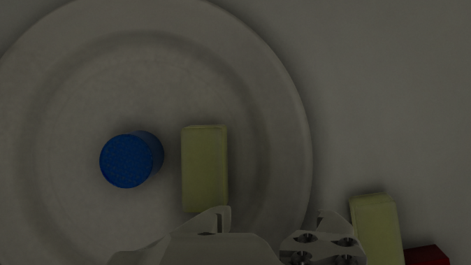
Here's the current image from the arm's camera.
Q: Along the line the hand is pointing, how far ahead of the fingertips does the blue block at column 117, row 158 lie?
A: Approximately 3.0 cm
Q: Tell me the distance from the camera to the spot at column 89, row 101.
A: Approximately 24.3 cm
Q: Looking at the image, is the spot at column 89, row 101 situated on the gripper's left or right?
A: Left
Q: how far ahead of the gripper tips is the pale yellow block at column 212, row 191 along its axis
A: Approximately 2.8 cm
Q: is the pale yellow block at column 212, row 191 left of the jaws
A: Yes
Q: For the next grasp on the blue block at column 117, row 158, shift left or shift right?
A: Left
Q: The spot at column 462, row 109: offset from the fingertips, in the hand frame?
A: 10.0 cm to the right, 3.6 cm up, 5.0 cm forward
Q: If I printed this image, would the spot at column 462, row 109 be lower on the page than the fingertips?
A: No
